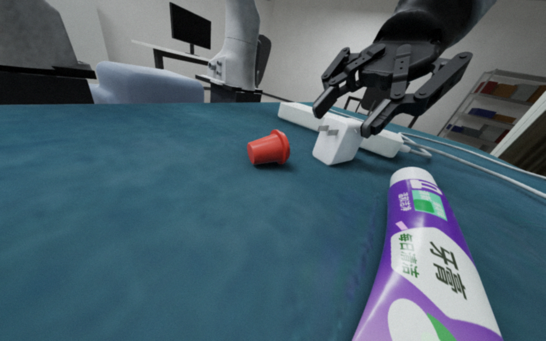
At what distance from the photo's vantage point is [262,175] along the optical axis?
139 millimetres

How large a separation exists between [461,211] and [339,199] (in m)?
0.136

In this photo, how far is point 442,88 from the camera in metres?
0.153

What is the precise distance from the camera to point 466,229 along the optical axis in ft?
0.445

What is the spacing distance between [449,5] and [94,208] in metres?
0.328

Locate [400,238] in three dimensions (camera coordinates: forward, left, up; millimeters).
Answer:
(82, -64, -34)

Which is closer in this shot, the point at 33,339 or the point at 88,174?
the point at 33,339

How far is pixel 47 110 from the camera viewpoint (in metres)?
0.156

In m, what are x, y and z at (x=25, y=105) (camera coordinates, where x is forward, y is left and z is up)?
(0.155, 0.235, 0.062)

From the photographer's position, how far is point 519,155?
712 millimetres

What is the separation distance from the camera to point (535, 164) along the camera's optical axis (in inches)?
27.10

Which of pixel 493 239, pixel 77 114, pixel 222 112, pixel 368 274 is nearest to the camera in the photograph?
pixel 368 274

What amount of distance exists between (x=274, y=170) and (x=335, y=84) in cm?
14.7

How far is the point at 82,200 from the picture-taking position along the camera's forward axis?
3.26 inches

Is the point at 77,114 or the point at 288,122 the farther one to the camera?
the point at 288,122

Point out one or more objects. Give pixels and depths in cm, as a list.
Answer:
- white adapter (343, 137): 16.8 cm
- small red cup (260, 150): 13.9 cm
- power strip cord (415, 136): 53.3 cm

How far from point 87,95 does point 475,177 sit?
0.697 meters

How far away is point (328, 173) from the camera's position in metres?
0.170
